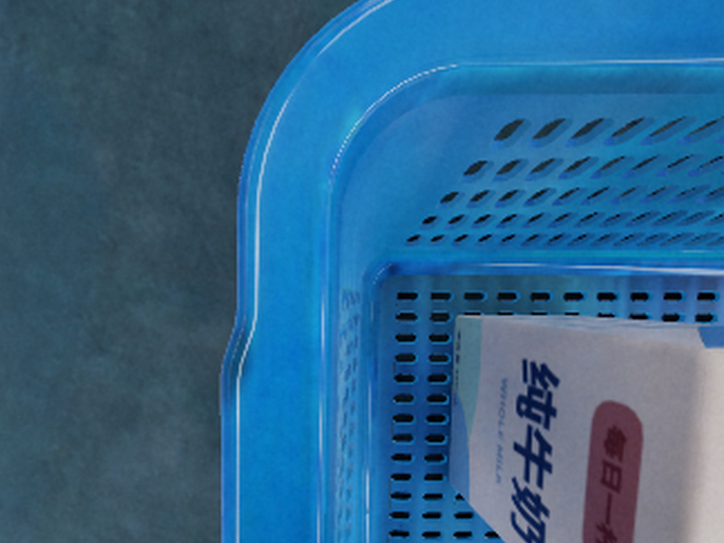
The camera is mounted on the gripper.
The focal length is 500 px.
- For the blue basket near x=313, y=206 and the point at x=586, y=389, which is farther from the camera? Answer in a sentence.
- Out of the blue basket near x=313, y=206 and the point at x=586, y=389, the one further from the camera is the point at x=586, y=389.
- What's the straight distance from the blue basket near x=313, y=206 over to the point at x=586, y=389? Answer in a sentence.
- The point at x=586, y=389 lies at a distance from the blue basket near x=313, y=206 of about 7.2 centimetres.
- Say whether the point at x=146, y=159 is located less than 10 centimetres from the camera that shot this.
- No.
- Would the point at x=269, y=331 be more than 13 centimetres from the camera in this shot?
- No.
- Judge whether the point at x=137, y=177 lies more than 10 centimetres away from the camera.
- Yes.
- Please verify whether the lens is less than 25 centimetres from the point at x=416, y=271.
- Yes.
- Straight-line distance, the point at x=269, y=331 to the point at x=146, y=159? Answer in a sentence.
- From the point at x=269, y=331 to the point at x=146, y=159 it is 12.5 centimetres.
